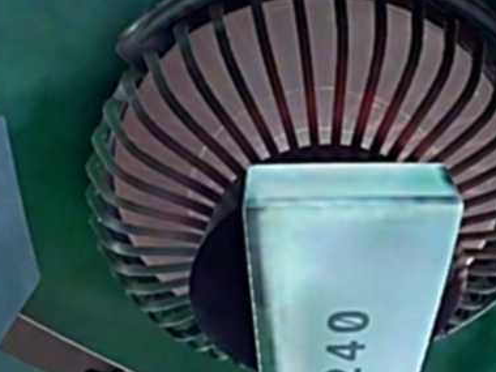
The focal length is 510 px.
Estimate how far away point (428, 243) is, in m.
0.099
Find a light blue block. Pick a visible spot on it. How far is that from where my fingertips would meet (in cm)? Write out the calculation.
Where the fingertips would meet: at (284, 196), depth ≈ 7.3 cm
Light blue block: at (355, 304), depth ≈ 11.1 cm
Ahead = object depth - fingertip depth = 11.1 - 7.3 = 3.8 cm
Right of the fingertips ≈ 1.6 cm
Down from the fingertips ≈ 2.0 cm
Total distance = √(ahead² + right² + down²) = √(3.8² + 1.6² + 2.0²) = 4.6 cm
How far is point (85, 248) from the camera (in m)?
0.205
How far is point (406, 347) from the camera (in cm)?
12.2
